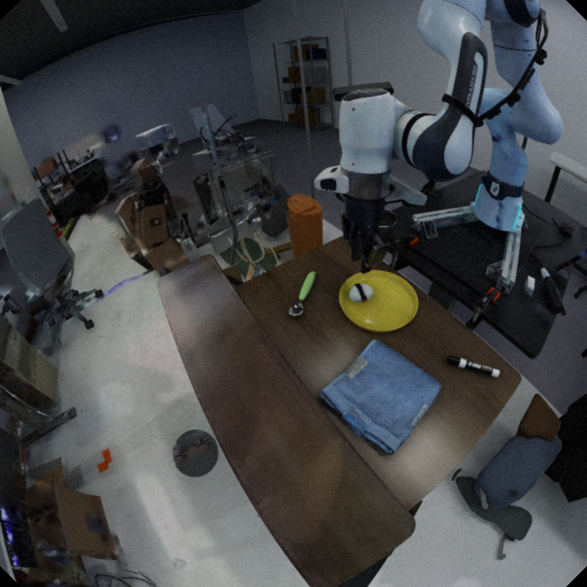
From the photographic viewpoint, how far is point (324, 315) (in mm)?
611

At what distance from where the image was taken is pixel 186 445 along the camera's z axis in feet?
3.461

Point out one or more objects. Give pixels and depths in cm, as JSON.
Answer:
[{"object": "green handled spoon", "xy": [293, 309], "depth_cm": 62.6}, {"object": "yellow plate", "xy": [403, 299], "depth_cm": 61.1}, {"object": "blue towel", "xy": [394, 396], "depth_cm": 43.7}]

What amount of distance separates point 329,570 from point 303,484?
114mm

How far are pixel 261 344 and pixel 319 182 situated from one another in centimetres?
28.9

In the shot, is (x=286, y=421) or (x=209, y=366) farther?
(x=209, y=366)

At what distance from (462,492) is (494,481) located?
18.6cm

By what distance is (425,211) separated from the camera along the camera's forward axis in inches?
32.62

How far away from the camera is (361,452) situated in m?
0.398

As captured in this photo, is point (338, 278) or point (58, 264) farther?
point (58, 264)

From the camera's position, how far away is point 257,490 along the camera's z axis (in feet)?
0.881

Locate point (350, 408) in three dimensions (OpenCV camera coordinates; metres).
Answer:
(0.097, 0.196, 0.435)

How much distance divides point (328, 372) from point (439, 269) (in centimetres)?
38.8

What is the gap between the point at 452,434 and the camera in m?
0.388

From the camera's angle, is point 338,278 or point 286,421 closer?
point 286,421

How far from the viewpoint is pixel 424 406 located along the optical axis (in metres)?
0.411

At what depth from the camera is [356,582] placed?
18.6cm

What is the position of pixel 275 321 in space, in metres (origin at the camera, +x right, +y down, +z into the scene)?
(-0.040, 0.062, 0.613)
